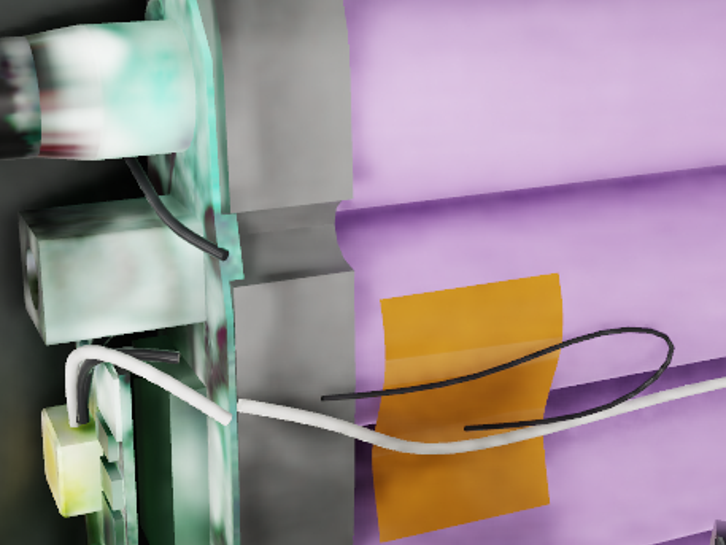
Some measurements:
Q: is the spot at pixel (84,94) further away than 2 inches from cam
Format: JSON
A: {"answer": true}
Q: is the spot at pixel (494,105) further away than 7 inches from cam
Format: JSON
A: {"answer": false}
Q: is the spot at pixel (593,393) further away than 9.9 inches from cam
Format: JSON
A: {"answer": false}
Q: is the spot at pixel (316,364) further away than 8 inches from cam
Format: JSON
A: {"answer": false}
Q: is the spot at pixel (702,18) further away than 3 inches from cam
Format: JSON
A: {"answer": true}
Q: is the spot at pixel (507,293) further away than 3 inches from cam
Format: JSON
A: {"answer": true}
